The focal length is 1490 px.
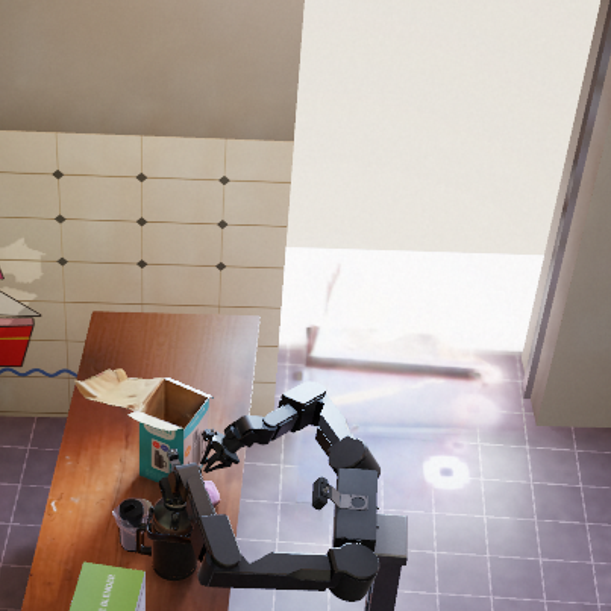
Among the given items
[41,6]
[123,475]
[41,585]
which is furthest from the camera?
[41,6]

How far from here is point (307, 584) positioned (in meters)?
3.868

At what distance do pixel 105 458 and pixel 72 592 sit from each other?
53.6 cm

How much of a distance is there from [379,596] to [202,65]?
198.6 cm

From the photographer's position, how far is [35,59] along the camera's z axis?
511.3 cm

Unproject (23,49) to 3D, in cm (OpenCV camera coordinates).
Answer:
(-95.5, -86.7, 508.5)

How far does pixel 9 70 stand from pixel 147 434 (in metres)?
1.467

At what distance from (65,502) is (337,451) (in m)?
0.872

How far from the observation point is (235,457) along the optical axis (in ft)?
14.163

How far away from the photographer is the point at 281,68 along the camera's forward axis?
5.172 metres

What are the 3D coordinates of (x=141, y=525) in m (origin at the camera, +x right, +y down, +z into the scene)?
(-0.469, 0.629, 4.242)

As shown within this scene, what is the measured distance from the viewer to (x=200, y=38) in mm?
5085

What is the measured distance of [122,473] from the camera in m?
4.600

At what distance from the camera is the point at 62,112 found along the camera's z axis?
206.77 inches

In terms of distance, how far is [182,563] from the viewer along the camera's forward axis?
166.97 inches

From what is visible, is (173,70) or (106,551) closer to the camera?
(106,551)

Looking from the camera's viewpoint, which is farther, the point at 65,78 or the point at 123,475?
the point at 65,78
